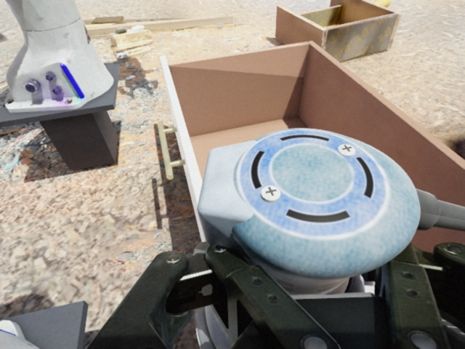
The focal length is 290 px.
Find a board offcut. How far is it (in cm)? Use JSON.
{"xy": [129, 47], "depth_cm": 126.2}
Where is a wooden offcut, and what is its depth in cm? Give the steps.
Location: (119, 41)
Edges: (110, 41), (151, 34)
Size in pixels = sqrt((151 - 110)^2 + (41 - 34)^2) = 42 px
True size: about 19.1 cm
Depth = focal length * true size / size in pixels = 290 * 19.1 / 42 = 131.9 cm
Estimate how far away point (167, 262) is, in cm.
11.0
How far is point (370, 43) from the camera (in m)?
1.090
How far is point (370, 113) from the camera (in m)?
0.557
